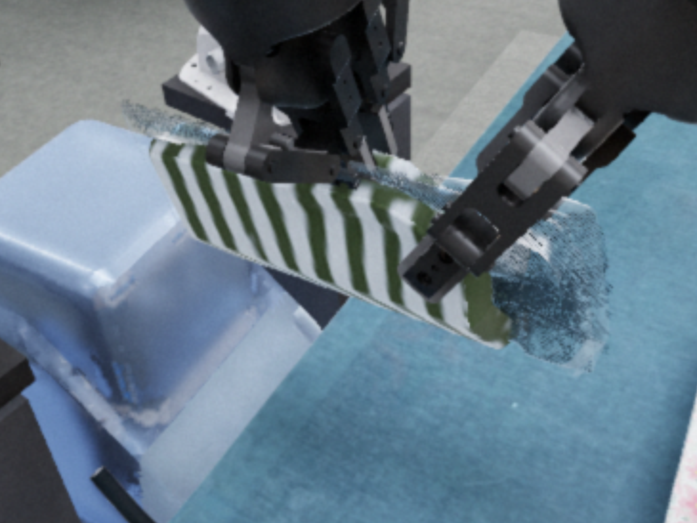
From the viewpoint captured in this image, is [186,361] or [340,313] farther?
[186,361]

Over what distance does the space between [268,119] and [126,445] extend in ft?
1.85

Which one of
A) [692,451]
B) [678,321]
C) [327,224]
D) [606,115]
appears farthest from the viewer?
[678,321]

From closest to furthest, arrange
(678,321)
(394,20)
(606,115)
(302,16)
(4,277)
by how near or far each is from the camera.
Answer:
1. (302,16)
2. (606,115)
3. (394,20)
4. (678,321)
5. (4,277)

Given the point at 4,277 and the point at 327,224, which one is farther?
the point at 4,277

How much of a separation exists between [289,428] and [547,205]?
1.239 ft

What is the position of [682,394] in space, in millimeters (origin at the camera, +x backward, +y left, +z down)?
(-636, -228, 91)

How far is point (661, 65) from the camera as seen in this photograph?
28.0cm

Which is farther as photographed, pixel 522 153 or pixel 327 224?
pixel 327 224

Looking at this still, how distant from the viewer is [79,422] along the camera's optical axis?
2.688 feet

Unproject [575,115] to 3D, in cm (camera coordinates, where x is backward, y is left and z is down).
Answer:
(-30.2, -7.5, -4.9)

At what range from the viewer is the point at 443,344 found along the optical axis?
679 millimetres

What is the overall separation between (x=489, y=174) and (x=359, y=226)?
12.1cm

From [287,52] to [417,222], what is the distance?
107mm

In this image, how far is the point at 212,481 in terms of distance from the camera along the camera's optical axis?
0.60 m

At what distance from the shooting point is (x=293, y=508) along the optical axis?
580mm

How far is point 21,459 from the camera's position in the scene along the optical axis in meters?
0.68

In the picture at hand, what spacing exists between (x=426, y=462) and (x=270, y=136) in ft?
1.13

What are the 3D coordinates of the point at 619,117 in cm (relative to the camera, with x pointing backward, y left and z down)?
(-29.7, -8.8, -4.7)

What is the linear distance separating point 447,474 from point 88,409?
358mm

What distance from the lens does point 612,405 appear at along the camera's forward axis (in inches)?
24.83

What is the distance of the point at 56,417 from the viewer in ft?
2.76

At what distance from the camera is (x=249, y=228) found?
44.9 cm
